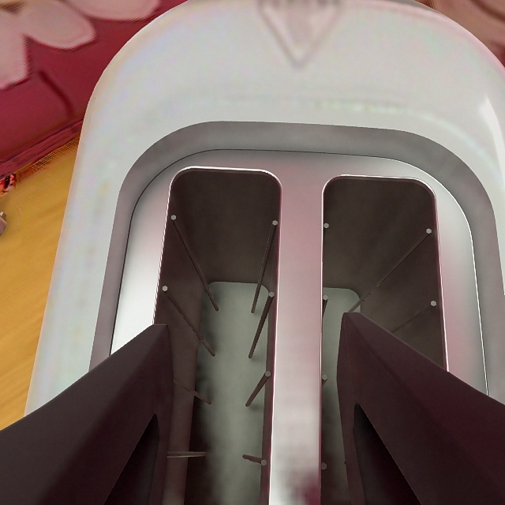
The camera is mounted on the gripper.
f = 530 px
In the wrist camera view, aligning the jaws with the point at (x=377, y=81) takes a move of 0.033 m to the right and 0.029 m up.
The TCP, moving up or down in the tool frame to center on the point at (x=460, y=166), needs to go 0.012 m up.
Centering the claw on the point at (x=157, y=117) means moving it 0.025 m to the left and 0.022 m up.
The TCP must translate sideways to align with the point at (x=460, y=166), by 0.053 m to the right.
The approach-axis offset between the TCP and the point at (x=157, y=117) is 0.067 m.
Ignoring sideways offset, the point at (x=377, y=81) is ahead of the fingertips along the approach axis by 0.076 m.
